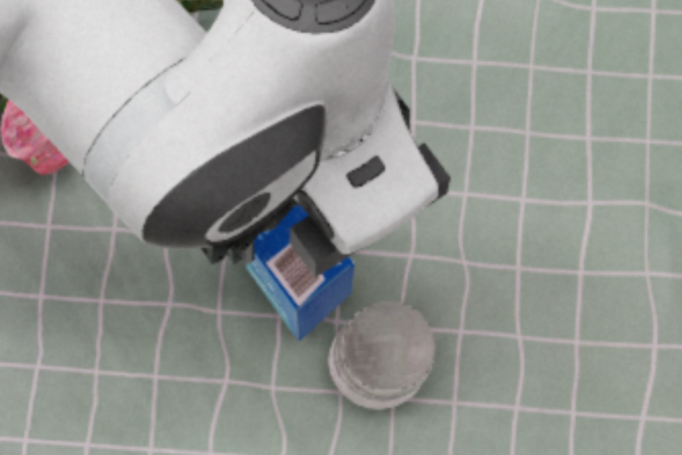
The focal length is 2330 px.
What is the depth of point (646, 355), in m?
1.550
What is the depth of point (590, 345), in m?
1.549
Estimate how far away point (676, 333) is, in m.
1.557
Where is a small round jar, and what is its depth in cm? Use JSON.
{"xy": [379, 355], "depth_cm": 149.6}
